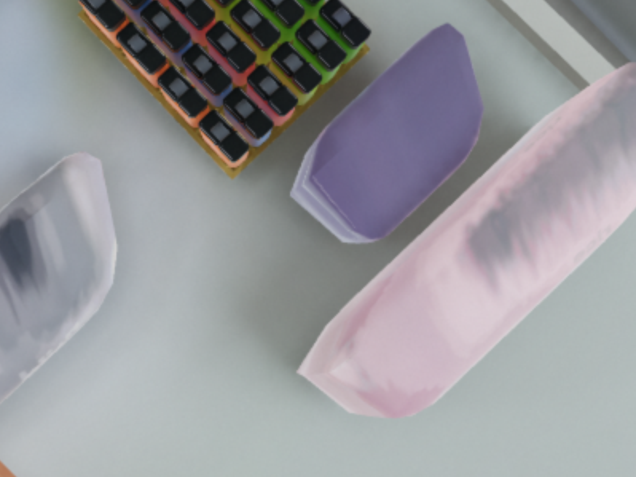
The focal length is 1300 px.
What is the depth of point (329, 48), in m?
0.492
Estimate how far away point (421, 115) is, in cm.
48.8
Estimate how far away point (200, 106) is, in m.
0.491
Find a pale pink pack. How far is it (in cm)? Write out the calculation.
Pixel: (396, 369)
Edge pixels: (459, 196), (549, 292)
Size in the image = √((549 − 459)² + (292 − 196)²) = 132 px
True size ≈ 4.8 cm
Depth = focal length × true size ÷ size in the image = 1300 × 4.8 ÷ 132 = 47.3 cm
